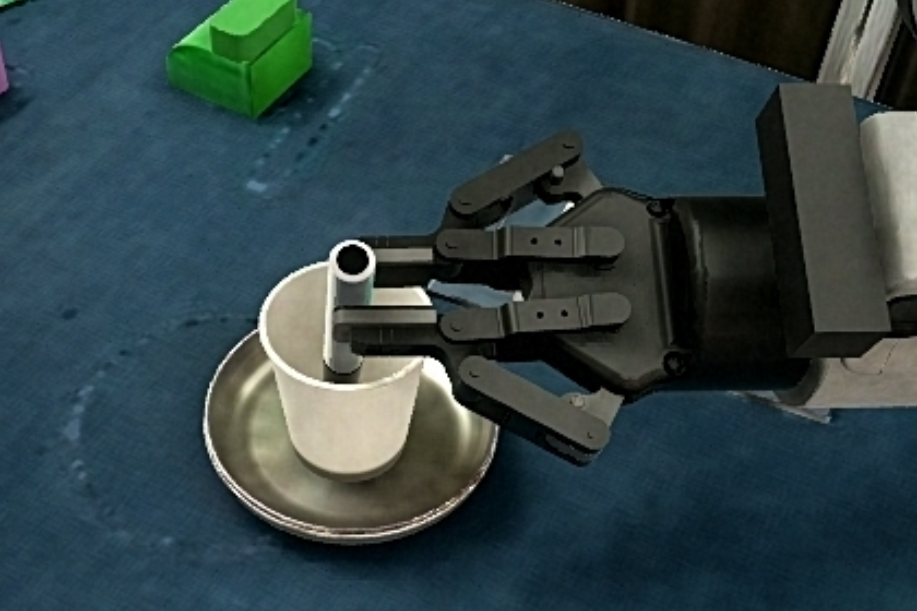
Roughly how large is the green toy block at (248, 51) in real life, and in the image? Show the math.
Physical size ≈ 7.8 cm
Edge pixels: (198, 97), (296, 8)
Size in pixels = √((296 - 198)² + (97 - 8)²) = 132 px
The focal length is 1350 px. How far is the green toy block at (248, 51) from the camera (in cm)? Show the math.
Depth = focal length · physical size / size in pixels = 1350 · 7.8 / 132 = 79.8 cm
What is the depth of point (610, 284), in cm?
50.1
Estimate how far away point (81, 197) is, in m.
0.747
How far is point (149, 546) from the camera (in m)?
0.594
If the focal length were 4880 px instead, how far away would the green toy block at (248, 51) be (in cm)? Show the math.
Depth = focal length · physical size / size in pixels = 4880 · 7.8 / 132 = 288.4 cm
